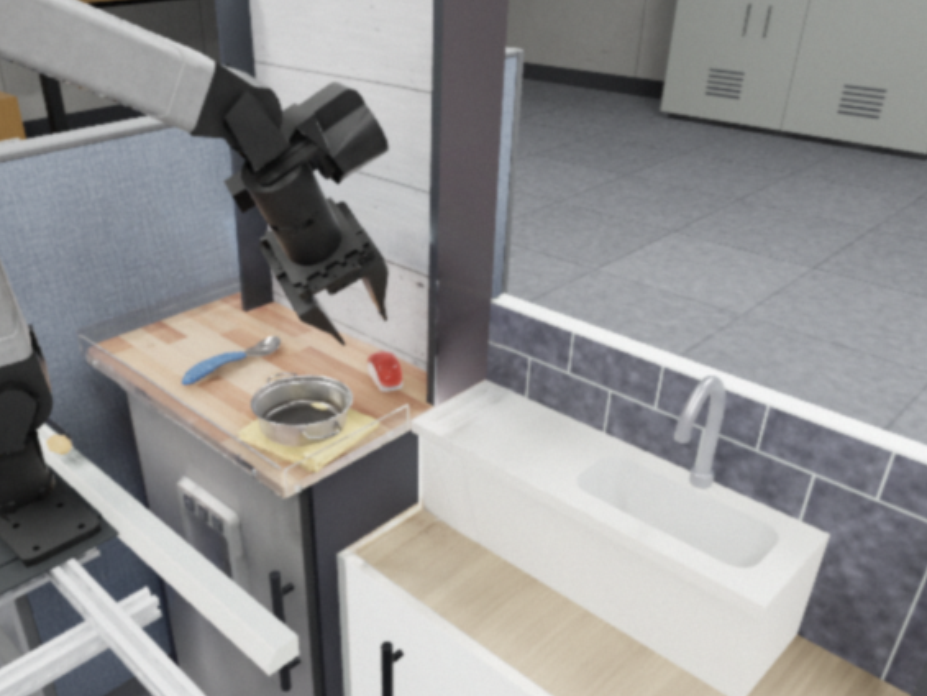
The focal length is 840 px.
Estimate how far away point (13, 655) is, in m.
1.361
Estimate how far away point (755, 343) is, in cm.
227.8
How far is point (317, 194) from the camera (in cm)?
72.4
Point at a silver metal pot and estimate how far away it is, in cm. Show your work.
Pixel: (286, 401)
Edges: (252, 409), (347, 409)
Size in pixels = 347 − 252 = 95 px
Physical size ≈ 9.6 cm
Depth = focal length × physical size / size in pixels = 840 × 9.6 / 95 = 84.9 cm
